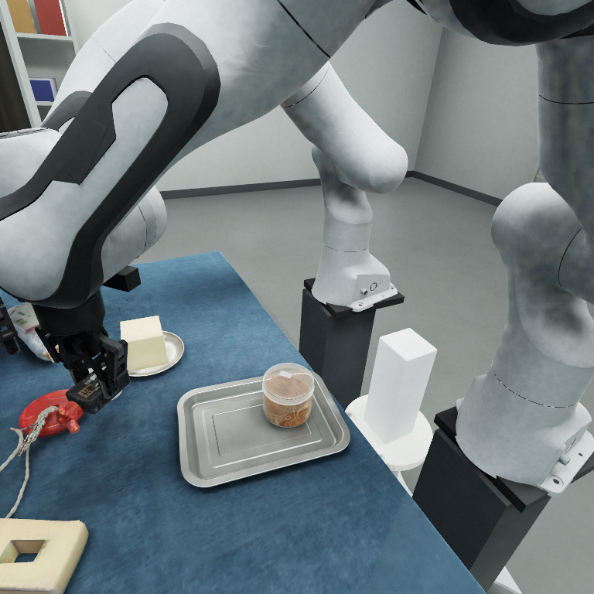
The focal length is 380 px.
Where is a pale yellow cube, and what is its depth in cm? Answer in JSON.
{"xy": [148, 348], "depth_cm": 69.5}
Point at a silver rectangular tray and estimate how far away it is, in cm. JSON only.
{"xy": [210, 449], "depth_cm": 57.2}
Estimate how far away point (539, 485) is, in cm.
52.8
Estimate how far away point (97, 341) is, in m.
0.478
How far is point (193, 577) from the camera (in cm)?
43.1
